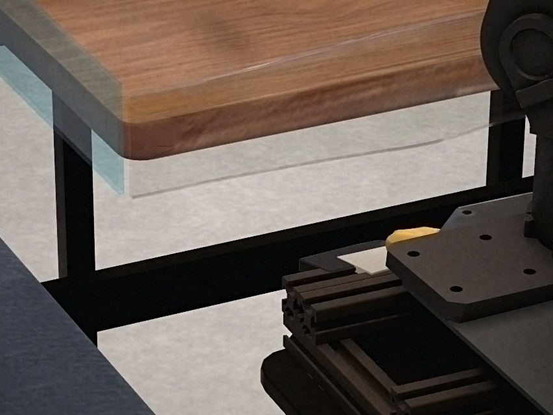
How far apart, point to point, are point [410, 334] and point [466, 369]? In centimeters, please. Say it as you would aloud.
four centimetres
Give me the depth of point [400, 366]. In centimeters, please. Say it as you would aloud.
one hundred twenty centimetres
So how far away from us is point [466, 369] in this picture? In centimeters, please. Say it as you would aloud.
one hundred twenty centimetres
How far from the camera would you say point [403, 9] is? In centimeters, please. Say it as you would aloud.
one hundred thirty-eight centimetres
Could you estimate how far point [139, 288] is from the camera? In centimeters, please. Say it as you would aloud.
one hundred seventy-one centimetres
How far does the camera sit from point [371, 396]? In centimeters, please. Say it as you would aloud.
one hundred thirteen centimetres
